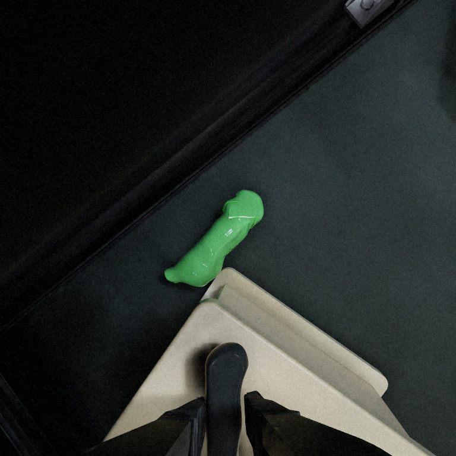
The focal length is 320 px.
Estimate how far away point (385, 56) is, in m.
0.242
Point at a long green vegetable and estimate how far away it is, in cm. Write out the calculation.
Pixel: (215, 238)
Endpoints: (182, 282), (259, 196)
Span in pixels = √((259 - 182)² + (282 - 196)²) = 115 px
Actual span ≈ 8.3 cm
Depth = focal length · actual span / span in pixels = 320 · 8.3 / 115 = 23.1 cm
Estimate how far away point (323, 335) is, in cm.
23.6
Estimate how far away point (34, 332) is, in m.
0.269
